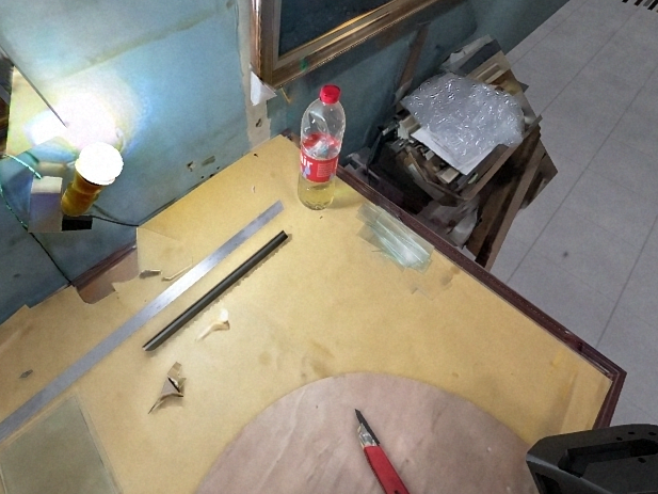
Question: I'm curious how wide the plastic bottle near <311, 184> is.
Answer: 7.4cm

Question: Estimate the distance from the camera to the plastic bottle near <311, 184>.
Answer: 66.5cm

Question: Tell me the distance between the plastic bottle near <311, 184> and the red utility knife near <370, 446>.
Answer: 47.7cm

